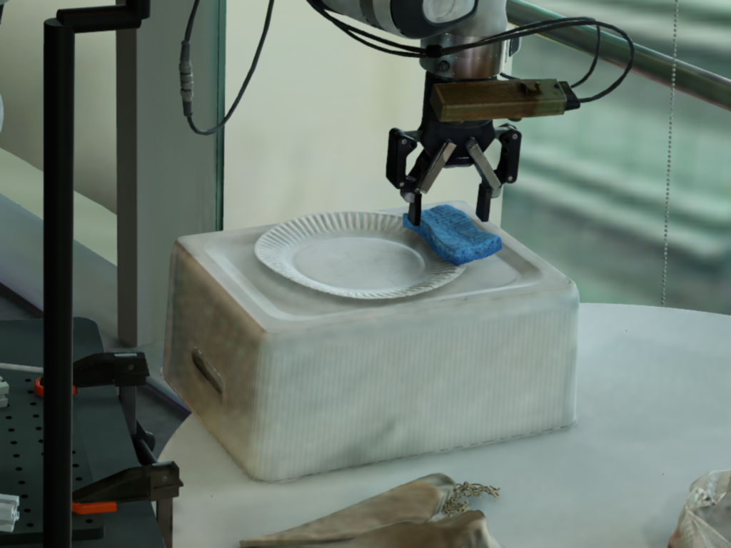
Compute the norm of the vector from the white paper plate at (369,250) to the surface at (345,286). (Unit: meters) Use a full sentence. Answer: The 3D distance between the white paper plate at (369,250) and the surface at (345,286) comes to 0.10 m.
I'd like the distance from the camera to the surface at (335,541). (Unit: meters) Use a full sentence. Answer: The surface at (335,541) has a depth from the camera of 2.18 m.
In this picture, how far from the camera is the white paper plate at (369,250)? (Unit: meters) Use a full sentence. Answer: Looking through the camera, the white paper plate at (369,250) is about 2.48 m away.
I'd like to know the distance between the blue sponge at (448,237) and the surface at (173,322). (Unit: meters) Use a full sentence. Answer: The estimated distance from the surface at (173,322) to the blue sponge at (448,237) is 0.31 m.
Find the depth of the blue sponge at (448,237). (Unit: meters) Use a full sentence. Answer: The range from the camera to the blue sponge at (448,237) is 2.44 m.
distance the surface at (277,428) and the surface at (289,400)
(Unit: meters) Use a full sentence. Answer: The 3D distance between the surface at (277,428) and the surface at (289,400) comes to 0.03 m.
